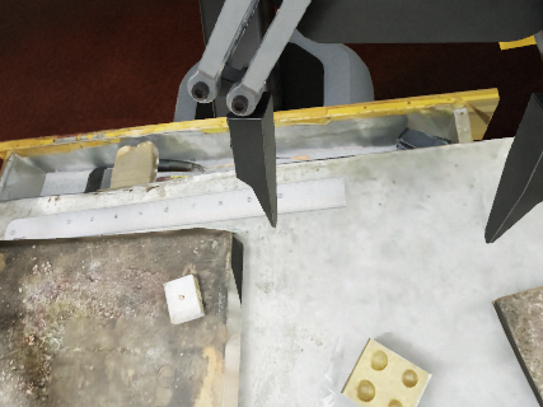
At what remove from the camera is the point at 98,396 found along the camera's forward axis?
0.266 meters

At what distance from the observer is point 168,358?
0.264 m

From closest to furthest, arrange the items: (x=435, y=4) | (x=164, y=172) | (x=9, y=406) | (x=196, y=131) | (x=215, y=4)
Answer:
(x=435, y=4) → (x=9, y=406) → (x=196, y=131) → (x=164, y=172) → (x=215, y=4)

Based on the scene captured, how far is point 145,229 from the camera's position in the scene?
0.338 m

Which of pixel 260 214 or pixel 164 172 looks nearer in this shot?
pixel 260 214

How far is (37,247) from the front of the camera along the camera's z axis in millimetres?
327

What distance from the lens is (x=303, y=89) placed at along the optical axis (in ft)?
2.948

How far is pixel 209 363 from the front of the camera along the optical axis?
25.6 centimetres

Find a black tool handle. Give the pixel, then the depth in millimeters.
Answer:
(172,164), 613 millimeters

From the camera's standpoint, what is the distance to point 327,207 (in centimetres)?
30.4

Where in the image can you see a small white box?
(176, 313)

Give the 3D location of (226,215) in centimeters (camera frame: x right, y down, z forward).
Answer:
(-3.7, 1.0, 32.3)

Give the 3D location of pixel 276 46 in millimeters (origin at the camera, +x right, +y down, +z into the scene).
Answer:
(1, -42, 105)

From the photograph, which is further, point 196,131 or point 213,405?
point 196,131

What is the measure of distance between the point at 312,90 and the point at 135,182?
0.596 metres

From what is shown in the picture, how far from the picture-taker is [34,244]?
328mm

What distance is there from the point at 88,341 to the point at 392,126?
42.4 cm

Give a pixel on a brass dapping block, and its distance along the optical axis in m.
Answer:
[369,380], 0.225 m

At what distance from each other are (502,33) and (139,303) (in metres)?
0.269

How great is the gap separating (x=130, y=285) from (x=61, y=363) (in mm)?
74
